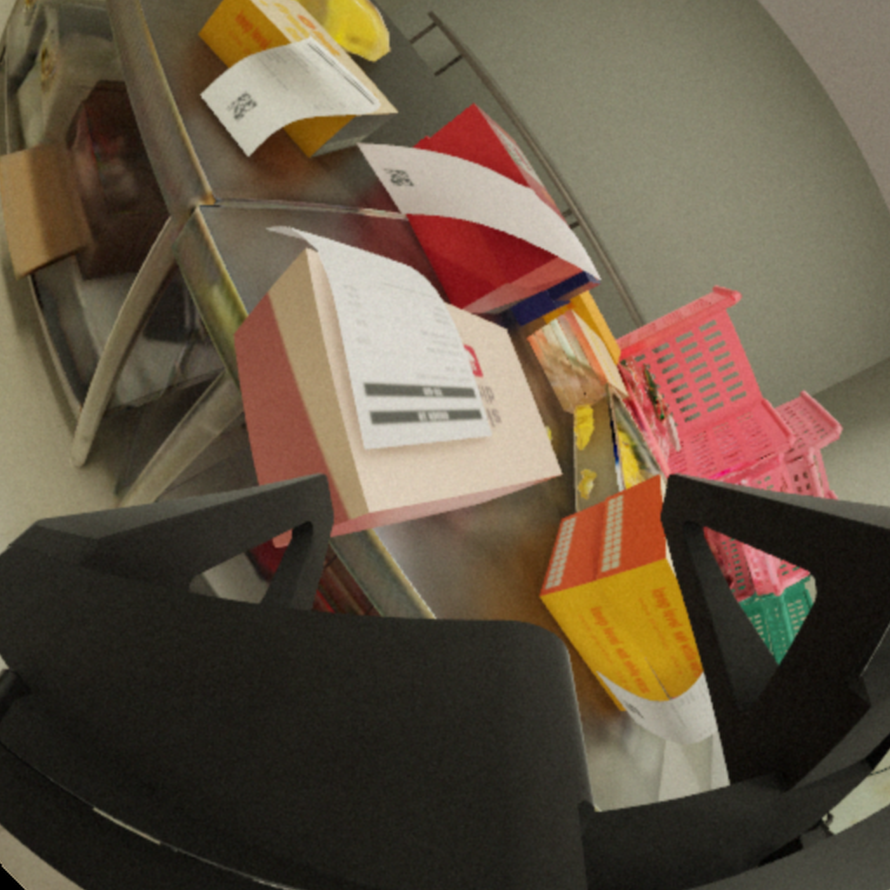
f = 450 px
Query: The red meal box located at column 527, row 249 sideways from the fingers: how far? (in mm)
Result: With respect to the gripper tips, the lateral displacement of the red meal box located at column 527, row 249 is 32 mm to the right.
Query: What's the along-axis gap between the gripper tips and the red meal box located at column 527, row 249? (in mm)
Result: The gripper's remaining advance to be level with the red meal box located at column 527, row 249 is 298 mm.
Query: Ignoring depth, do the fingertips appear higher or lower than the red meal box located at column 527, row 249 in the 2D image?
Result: In the 2D image, the fingertips appear lower than the red meal box located at column 527, row 249.
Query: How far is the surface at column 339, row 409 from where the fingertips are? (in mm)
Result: The separation between the fingertips and the surface at column 339, row 409 measures 66 mm.
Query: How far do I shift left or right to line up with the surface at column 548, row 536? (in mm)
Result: To line the gripper up with the surface at column 548, row 536, it needs to move 51 mm to the right.
